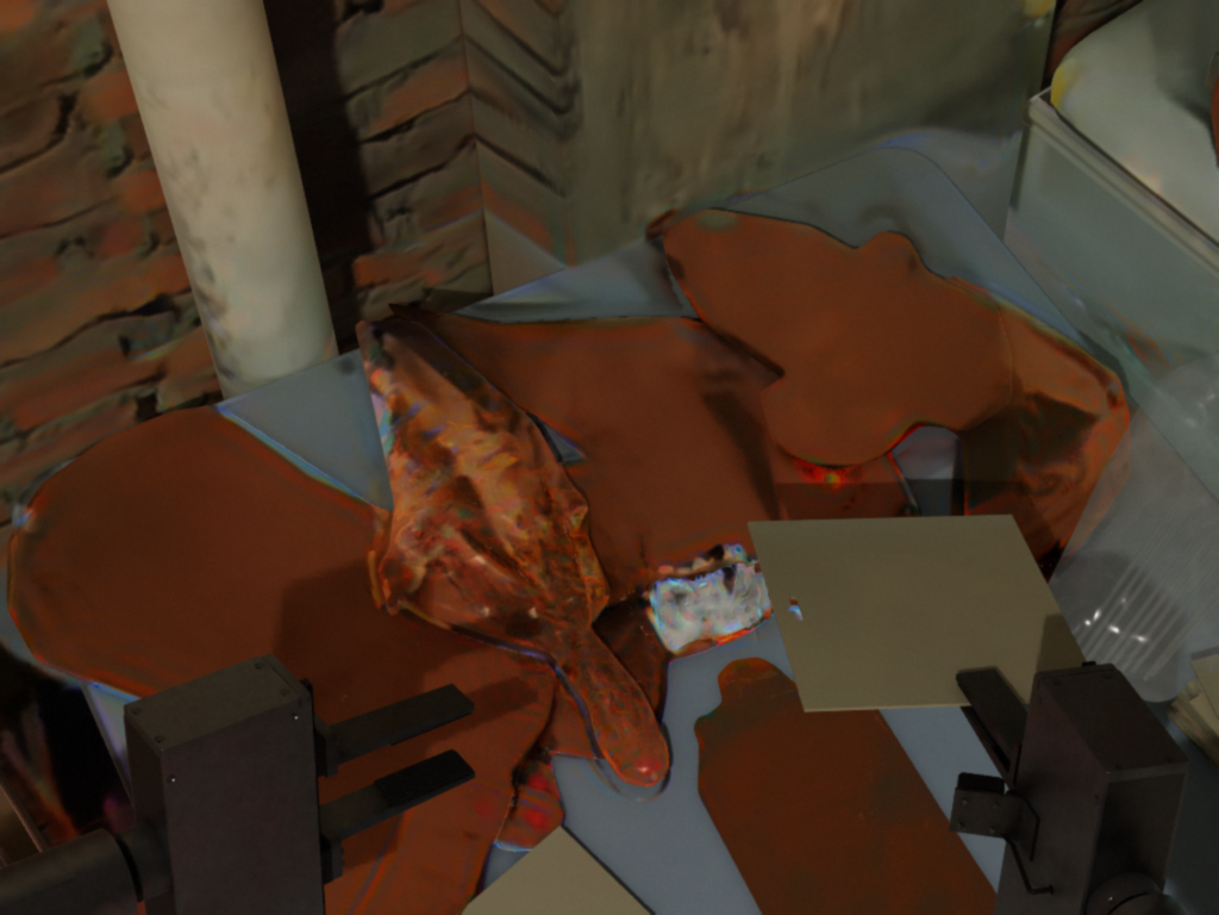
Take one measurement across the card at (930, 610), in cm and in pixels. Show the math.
True span ≈ 17.0 cm
Opposite edges: (775, 616), (1058, 606)
Apparent span = √((1058 - 775)² + (616 - 606)²) = 283 px
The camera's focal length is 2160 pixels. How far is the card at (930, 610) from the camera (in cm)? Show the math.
Distance = focal length · true span / apparent span = 2160 · 17.0 / 283 = 129.8 cm
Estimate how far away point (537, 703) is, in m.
1.474
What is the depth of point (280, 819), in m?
1.108
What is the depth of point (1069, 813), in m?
1.049
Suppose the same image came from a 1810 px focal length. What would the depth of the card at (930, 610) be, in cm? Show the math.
Distance = focal length · true span / apparent span = 1810 · 17.0 / 283 = 108.7 cm
